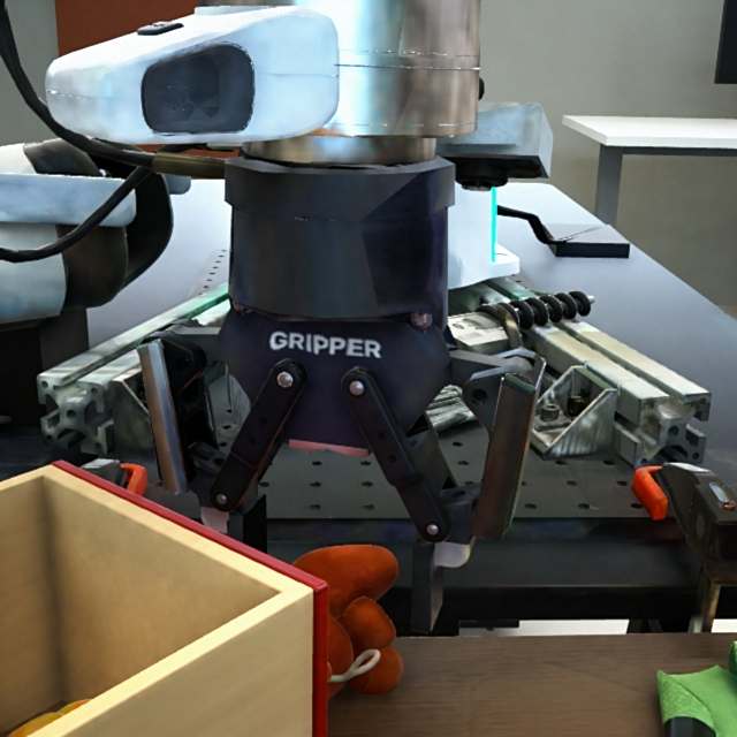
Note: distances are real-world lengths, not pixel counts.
The Euclidean distance from pixel x=435, y=36 to pixel x=151, y=413 measures 17 centimeters.
Between pixel x=48, y=228 and pixel x=151, y=413, the one that lies farther from the camera is pixel x=48, y=228.
The estimated depth of pixel x=176, y=361 from the camera is 36 centimeters.
Measured from the camera, pixel x=209, y=171 is 34 centimeters away.
Of the two, pixel x=65, y=542 and pixel x=210, y=235, the one nearest the camera is pixel x=65, y=542.
Pixel x=435, y=36 has a depth from the camera of 29 centimeters.
